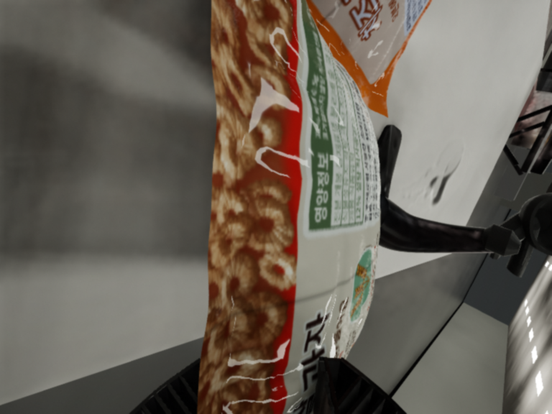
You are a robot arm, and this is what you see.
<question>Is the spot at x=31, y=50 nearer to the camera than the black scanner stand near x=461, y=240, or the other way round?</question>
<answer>spot at x=31, y=50</answer>
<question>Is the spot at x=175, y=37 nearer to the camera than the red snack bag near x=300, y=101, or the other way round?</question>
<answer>red snack bag near x=300, y=101</answer>
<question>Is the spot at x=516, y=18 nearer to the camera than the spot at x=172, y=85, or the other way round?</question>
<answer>spot at x=172, y=85</answer>
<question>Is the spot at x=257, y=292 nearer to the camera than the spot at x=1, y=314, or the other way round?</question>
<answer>spot at x=257, y=292</answer>
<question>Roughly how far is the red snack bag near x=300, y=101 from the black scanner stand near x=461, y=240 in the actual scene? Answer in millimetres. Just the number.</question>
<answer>270</answer>
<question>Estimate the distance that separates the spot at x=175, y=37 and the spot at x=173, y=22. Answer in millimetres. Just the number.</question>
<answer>5</answer>
